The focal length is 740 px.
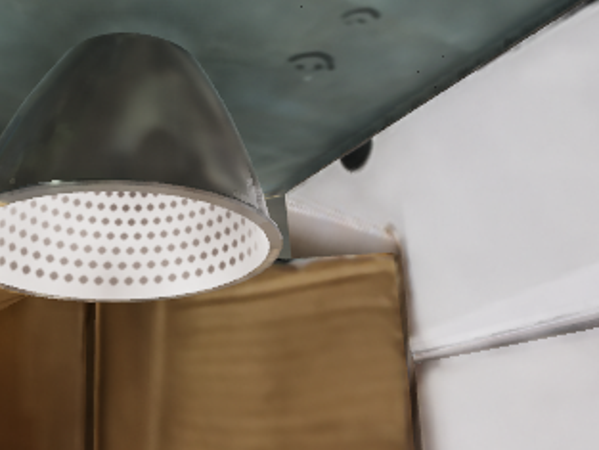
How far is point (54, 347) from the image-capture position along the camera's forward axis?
32.1cm

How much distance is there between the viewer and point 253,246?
0.185 meters

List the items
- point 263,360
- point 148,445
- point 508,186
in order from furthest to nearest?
point 148,445 → point 263,360 → point 508,186

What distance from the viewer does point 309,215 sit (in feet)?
0.855

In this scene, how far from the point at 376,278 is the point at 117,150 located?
103mm

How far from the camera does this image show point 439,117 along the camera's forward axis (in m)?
0.215

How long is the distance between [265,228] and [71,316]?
0.183 meters

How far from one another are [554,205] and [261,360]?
10.1cm

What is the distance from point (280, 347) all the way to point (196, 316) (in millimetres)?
35

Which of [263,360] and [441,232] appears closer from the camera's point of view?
[441,232]

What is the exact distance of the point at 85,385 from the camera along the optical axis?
0.296 m

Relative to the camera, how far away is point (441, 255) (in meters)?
0.209

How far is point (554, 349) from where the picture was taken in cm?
17.8

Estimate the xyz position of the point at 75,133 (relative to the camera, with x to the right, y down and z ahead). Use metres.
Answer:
(-0.043, -0.018, 0.139)

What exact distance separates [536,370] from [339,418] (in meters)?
0.062

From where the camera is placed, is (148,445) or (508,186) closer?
(508,186)

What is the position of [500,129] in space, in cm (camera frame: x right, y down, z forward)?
(5.2, -2.5, 19.7)

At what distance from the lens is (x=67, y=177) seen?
0.438 feet

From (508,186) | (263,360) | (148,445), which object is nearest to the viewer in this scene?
(508,186)

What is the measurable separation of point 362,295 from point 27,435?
0.628 ft

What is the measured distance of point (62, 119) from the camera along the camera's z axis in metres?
0.142

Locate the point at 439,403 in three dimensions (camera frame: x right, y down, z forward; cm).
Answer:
(3.8, 4.9, 20.6)
